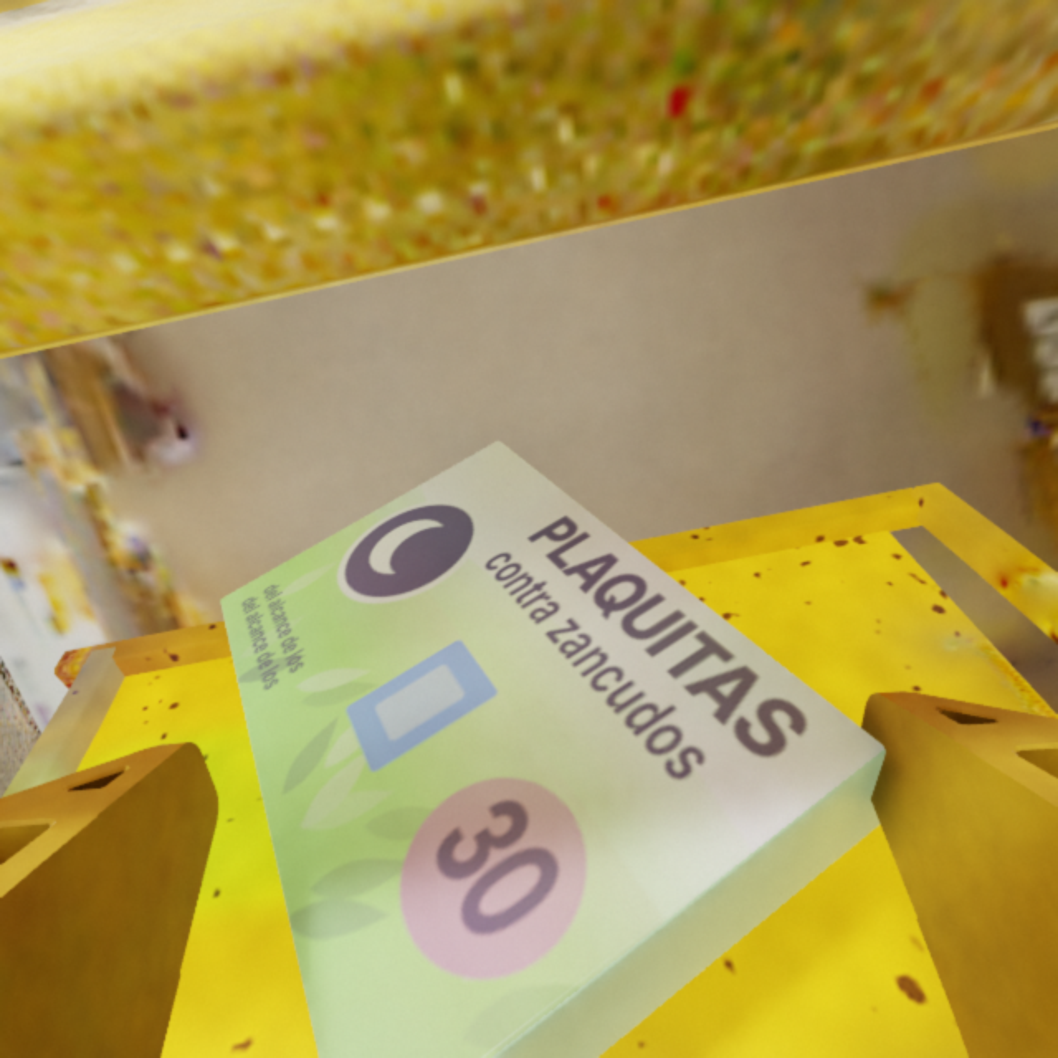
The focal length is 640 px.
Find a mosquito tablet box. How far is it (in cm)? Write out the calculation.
Position in the image: (610, 762)
Edge pixels: (290, 926), (692, 595)
Size in the image = √((692 - 290)² + (926 - 595)²) = 521 px
True size ≈ 8.2 cm
Depth = focal length · true size / size in the image = 640 · 8.2 / 521 = 10.1 cm
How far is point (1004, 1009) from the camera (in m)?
0.068
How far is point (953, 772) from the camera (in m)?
0.074
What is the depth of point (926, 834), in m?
0.080
